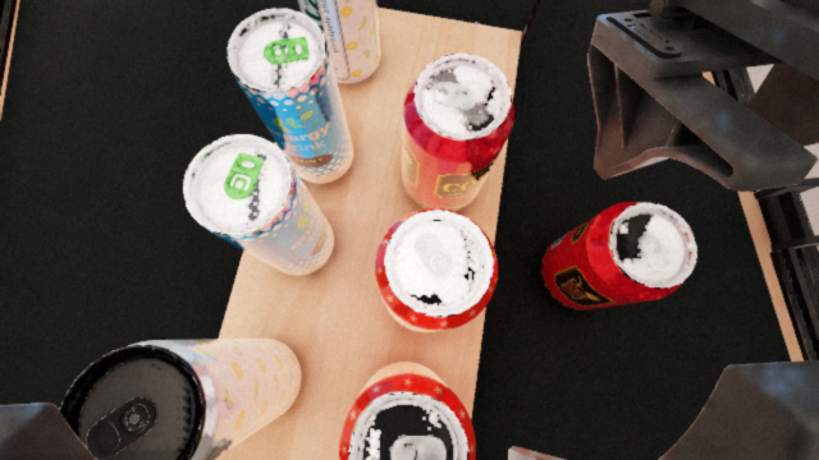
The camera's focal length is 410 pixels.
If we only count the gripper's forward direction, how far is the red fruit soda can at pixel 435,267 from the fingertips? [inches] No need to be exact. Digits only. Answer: 3
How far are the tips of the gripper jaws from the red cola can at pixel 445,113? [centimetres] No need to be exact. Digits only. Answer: 17
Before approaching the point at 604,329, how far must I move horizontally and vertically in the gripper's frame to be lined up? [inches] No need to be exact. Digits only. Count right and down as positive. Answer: [7, 3]
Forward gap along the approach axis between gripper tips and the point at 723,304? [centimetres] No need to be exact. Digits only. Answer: 20
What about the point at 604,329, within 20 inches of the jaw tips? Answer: Yes
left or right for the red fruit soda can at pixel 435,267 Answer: right
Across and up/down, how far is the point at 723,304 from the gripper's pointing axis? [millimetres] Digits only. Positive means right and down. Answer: [292, 60]
